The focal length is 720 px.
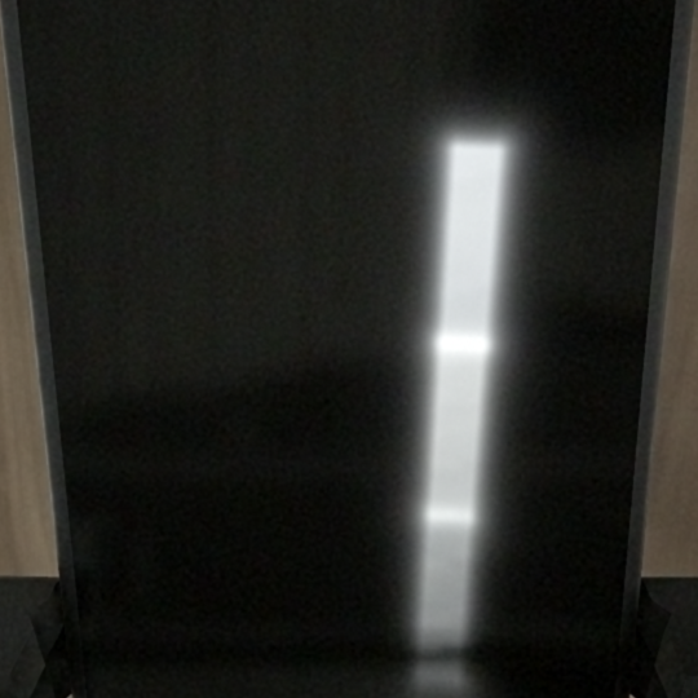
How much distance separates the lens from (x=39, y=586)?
0.304ft

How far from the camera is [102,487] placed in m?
0.09

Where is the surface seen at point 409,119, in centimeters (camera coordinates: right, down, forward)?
(0.7, -2.5, 7.8)

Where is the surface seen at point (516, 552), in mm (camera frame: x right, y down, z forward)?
(21, 26, 89)

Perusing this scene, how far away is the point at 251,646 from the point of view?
0.09m

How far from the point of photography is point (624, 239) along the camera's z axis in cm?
8.1

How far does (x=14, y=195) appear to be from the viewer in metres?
0.18

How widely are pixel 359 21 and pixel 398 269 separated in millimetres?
27

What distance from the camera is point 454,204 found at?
0.263 ft

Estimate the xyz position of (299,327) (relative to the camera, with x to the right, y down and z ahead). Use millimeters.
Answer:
(-6, -2, 84)

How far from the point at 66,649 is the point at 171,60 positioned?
7.6 cm

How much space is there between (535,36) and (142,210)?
0.05m

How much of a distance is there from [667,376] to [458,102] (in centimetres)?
13.4

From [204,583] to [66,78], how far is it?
0.06 meters

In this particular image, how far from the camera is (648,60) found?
77mm

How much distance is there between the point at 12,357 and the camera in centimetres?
18.8

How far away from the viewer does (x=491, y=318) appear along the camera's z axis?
0.08 metres
